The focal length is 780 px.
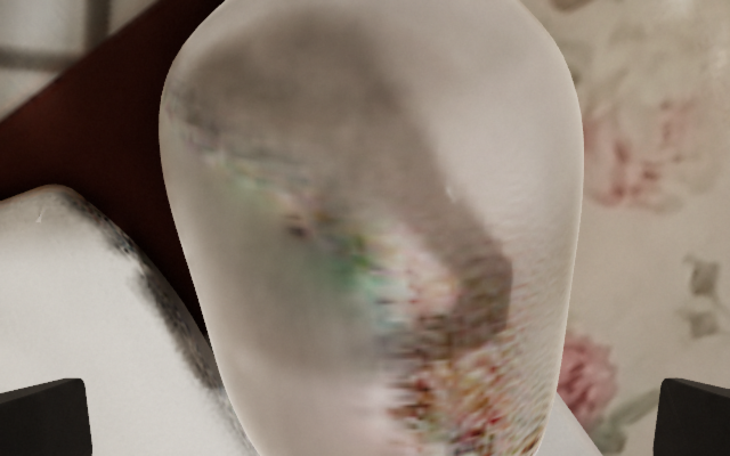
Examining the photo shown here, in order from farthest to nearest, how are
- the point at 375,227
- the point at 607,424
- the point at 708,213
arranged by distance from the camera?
1. the point at 607,424
2. the point at 708,213
3. the point at 375,227

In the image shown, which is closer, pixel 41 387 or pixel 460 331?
pixel 41 387

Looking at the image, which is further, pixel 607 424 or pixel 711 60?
pixel 607 424

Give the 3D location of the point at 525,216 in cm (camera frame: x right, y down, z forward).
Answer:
(2.9, -0.2, 14.3)

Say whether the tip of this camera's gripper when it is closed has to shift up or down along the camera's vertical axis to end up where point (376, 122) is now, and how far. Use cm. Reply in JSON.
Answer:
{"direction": "up", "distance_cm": 4.7}

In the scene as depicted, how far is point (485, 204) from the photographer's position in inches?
5.42

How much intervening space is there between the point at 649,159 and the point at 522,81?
11.1cm

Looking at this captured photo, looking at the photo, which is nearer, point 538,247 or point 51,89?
point 538,247

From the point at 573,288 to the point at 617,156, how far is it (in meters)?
0.044

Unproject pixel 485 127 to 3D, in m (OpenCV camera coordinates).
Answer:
(0.021, -0.017, 0.135)

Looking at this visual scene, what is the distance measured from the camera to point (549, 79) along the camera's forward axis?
0.146 metres

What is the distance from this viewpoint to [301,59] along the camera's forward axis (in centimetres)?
13.3

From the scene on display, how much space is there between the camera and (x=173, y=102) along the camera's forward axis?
15.0 centimetres

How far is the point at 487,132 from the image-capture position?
0.135 metres

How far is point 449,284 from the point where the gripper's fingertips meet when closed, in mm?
30

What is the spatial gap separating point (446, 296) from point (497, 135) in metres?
0.030

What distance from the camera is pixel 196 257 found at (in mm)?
159

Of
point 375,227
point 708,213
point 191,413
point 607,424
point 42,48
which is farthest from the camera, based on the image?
point 607,424

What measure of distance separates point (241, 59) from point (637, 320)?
176 mm

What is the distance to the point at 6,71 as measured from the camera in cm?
18.2

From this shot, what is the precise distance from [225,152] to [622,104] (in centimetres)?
13.4

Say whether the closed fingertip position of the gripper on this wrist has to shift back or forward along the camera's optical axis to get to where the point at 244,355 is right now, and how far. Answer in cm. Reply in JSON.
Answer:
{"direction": "forward", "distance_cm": 3.9}

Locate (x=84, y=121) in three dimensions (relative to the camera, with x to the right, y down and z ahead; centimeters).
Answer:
(-6.8, -2.6, 19.1)

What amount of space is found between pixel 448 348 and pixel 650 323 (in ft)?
0.457

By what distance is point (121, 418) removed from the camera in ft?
0.685

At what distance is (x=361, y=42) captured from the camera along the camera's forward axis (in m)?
0.133

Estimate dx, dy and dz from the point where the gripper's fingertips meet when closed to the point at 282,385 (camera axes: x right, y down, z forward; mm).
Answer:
(-18, 2, 35)
